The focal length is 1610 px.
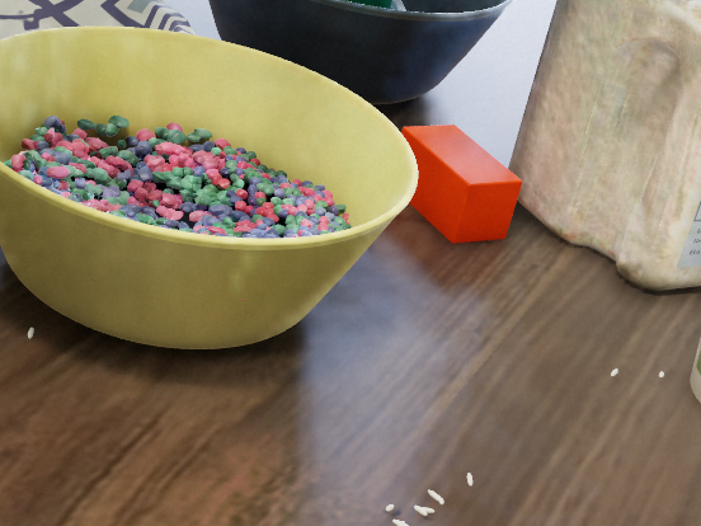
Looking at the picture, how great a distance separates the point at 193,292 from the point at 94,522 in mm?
92

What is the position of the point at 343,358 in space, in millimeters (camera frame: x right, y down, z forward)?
(-3, 36, 609)

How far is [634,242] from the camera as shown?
0.71 meters

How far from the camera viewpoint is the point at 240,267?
0.54 metres

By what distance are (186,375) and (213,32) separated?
1.098ft

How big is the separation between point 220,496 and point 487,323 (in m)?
0.18

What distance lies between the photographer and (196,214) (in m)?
0.65

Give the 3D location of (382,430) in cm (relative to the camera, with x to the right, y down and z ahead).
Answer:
(1.2, 5.9, 57.4)

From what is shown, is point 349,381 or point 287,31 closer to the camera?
point 349,381

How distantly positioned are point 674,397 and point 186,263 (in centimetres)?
21.7

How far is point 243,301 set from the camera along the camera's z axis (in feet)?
1.84

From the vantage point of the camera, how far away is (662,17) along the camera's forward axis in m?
0.68

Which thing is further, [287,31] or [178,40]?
[287,31]

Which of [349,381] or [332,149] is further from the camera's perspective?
[332,149]

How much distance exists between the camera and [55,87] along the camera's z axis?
2.131ft

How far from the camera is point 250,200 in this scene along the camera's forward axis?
0.64 meters

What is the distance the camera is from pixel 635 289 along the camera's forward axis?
0.71m
